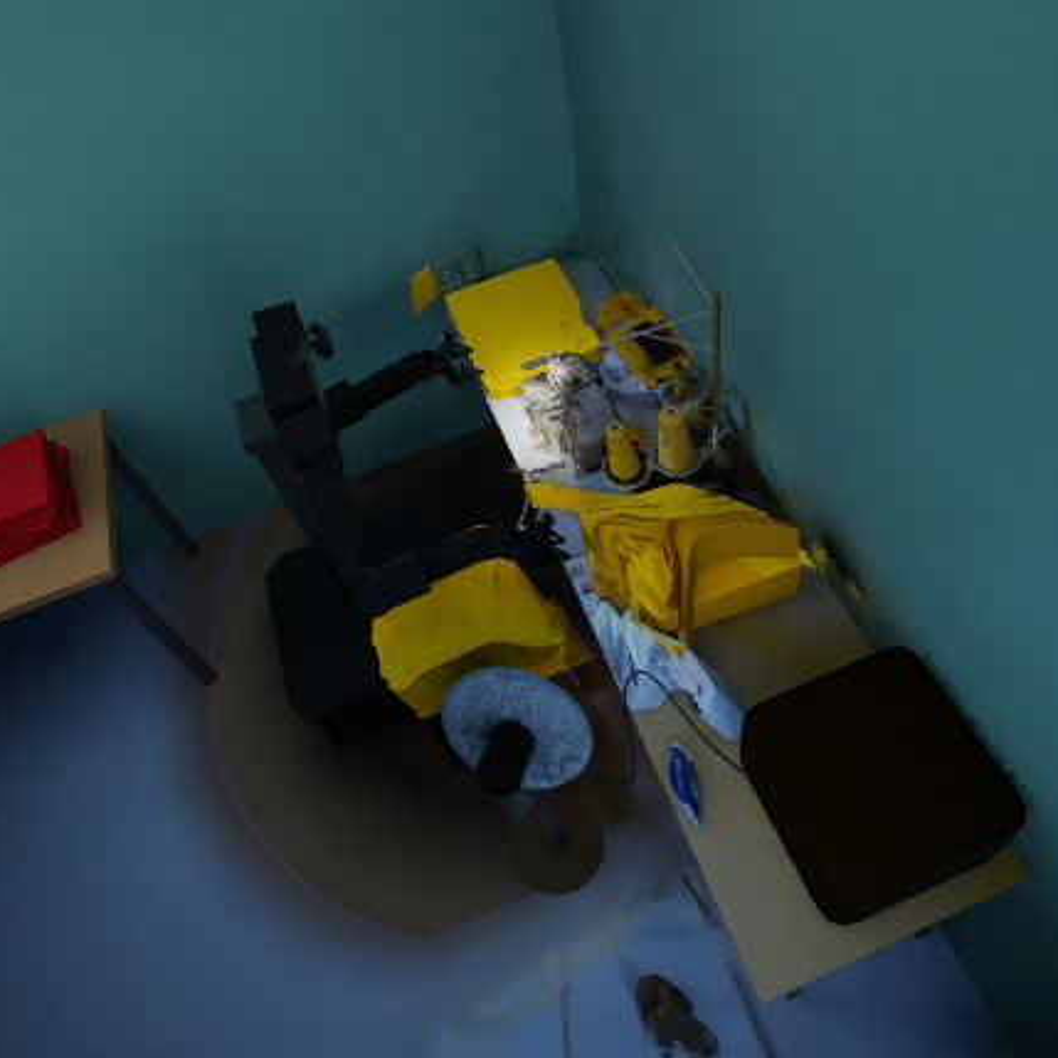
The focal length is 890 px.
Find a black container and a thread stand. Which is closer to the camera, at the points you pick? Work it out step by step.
Black container: pixel (891, 812), depth ~ 153.8 cm
Thread stand: pixel (716, 420), depth ~ 207.2 cm
Comparison: 153.8 < 207.2
Closer: black container
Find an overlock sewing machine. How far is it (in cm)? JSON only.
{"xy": [580, 371], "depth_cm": 232.2}
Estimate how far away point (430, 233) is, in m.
2.774
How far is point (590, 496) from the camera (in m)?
2.305
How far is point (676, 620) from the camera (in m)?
1.857
